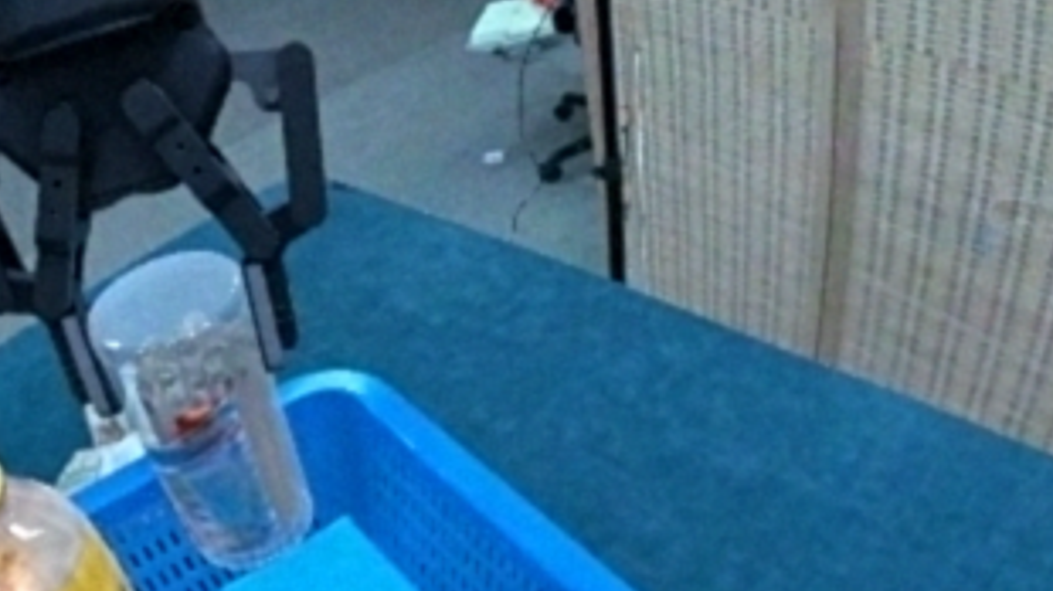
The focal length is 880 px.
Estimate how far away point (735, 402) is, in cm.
50.7
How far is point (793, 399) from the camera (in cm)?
49.9
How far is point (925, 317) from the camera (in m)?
1.046
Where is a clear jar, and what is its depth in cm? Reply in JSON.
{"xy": [219, 456], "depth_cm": 28.5}
